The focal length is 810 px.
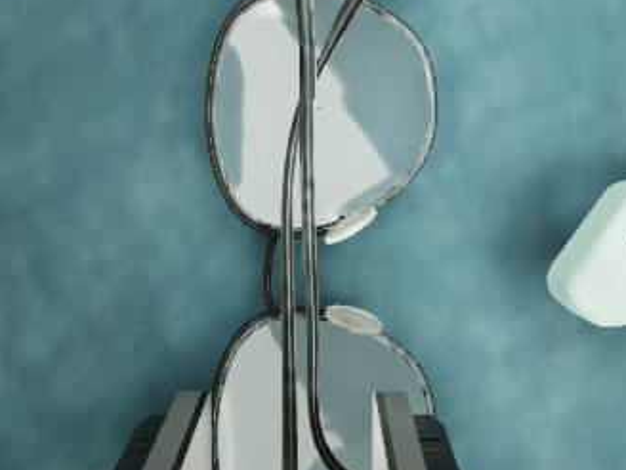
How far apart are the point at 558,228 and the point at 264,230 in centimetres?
6.6

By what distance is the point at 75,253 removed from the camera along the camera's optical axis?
6.93 inches

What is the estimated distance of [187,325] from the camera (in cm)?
17.9

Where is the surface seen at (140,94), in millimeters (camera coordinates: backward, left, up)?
(-173, 37, 30)

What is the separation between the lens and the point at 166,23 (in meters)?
0.172

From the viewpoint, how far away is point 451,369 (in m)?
0.183

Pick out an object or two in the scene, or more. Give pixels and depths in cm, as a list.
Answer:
- black eyeglasses (275, 419): 17.9 cm

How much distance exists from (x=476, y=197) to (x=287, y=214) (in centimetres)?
4.7

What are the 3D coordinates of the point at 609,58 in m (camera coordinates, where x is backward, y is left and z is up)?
(-0.178, -0.067, 0.040)

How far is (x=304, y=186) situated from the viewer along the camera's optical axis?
15.4 centimetres

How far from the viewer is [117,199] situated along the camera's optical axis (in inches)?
6.90

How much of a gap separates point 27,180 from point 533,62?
0.114m

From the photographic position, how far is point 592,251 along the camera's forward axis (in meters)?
0.151

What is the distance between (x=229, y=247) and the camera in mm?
178

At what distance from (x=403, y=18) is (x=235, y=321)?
76 mm
